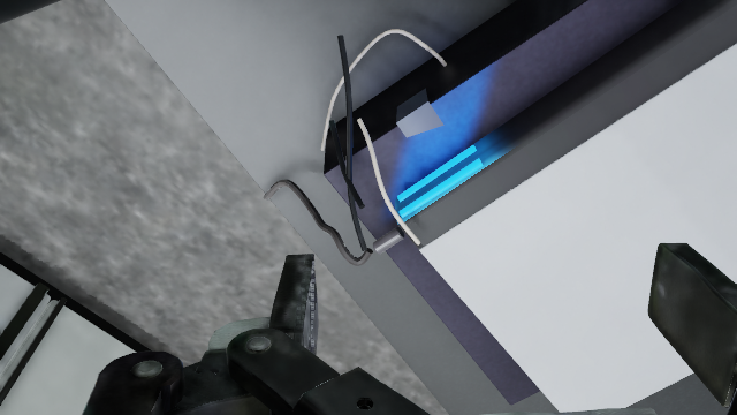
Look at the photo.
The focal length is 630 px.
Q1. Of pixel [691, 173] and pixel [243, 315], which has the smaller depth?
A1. Pixel [691, 173].

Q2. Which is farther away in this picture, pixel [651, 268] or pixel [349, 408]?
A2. Pixel [651, 268].

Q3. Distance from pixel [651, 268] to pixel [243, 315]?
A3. 132.4 cm.

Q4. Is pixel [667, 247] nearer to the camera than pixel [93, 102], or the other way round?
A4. Pixel [667, 247].

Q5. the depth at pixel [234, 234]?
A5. 153.5 cm.

